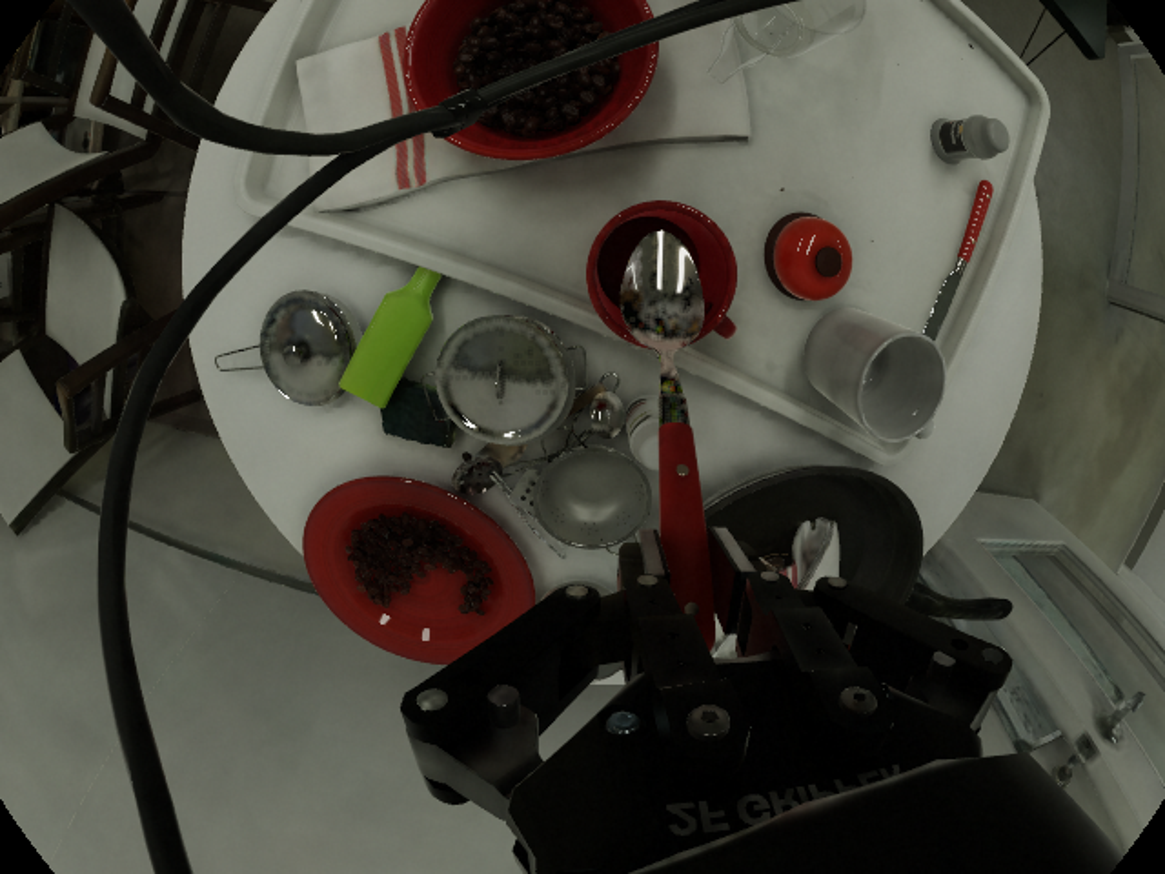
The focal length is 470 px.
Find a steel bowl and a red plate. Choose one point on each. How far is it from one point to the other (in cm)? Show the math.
Steel bowl: at (574, 499), depth ≈ 41.6 cm
Red plate: at (352, 505), depth ≈ 41.5 cm
Gap in the image plane ≈ 21.5 cm
Depth gap = 41.6 − 41.5 = 0.1 cm
Total distance = √(gap in the image plane² + depth gap²) = √(21.5² + 0.1²) = 21.5 cm
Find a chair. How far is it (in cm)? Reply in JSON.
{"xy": [81, 290], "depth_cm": 63.8}
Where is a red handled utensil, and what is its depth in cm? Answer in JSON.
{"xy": [663, 308], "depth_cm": 22.0}
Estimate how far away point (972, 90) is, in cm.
24.3
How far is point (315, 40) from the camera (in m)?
0.246
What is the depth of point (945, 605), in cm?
40.3
